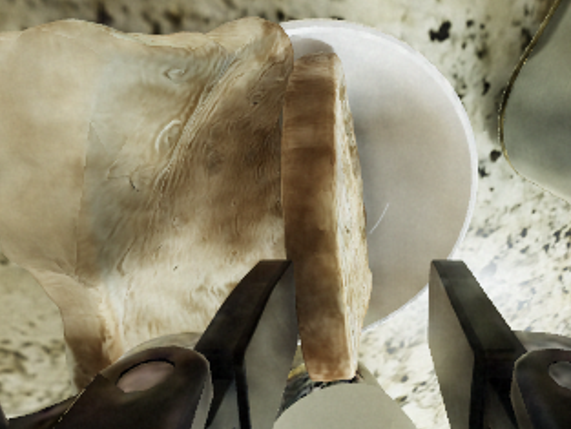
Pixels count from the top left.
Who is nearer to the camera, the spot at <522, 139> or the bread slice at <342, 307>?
Pretty sure it's the bread slice at <342, 307>.

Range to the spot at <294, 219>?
Around 3.4 inches.

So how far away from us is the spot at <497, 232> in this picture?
Somewhere near 7.9 inches.

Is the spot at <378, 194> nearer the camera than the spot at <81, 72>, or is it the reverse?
The spot at <81, 72> is closer.

